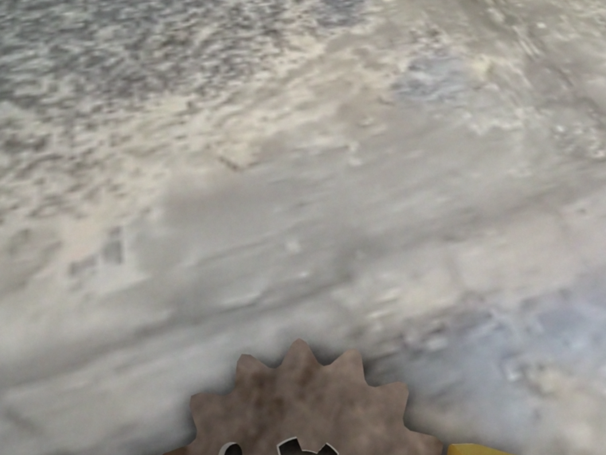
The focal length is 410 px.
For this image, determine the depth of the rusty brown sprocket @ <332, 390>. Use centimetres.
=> 9 centimetres.
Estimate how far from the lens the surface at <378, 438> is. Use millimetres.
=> 85 millimetres.
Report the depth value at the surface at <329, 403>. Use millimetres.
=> 89 millimetres.
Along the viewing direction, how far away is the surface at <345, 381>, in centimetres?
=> 9 centimetres.
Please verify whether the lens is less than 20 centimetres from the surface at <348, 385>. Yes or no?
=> Yes.
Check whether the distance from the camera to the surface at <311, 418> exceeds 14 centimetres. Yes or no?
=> No.
